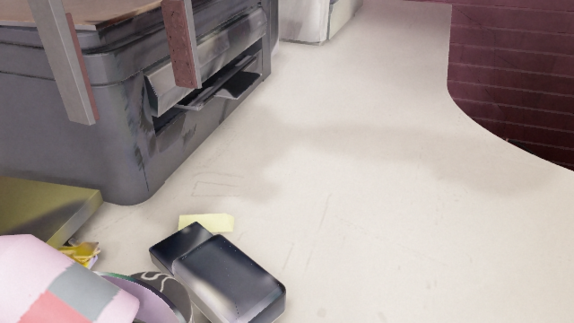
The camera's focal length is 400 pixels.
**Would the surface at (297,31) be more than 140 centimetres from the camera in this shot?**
No

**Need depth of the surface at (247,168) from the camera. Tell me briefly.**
Estimated at 42.4 centimetres.

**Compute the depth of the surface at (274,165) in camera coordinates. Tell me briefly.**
Around 42.8 centimetres.

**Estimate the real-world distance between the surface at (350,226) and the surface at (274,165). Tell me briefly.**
Around 11.6 centimetres, point to point.

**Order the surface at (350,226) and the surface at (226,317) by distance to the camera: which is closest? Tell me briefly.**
I'd say the surface at (226,317).

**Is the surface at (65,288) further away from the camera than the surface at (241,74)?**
No

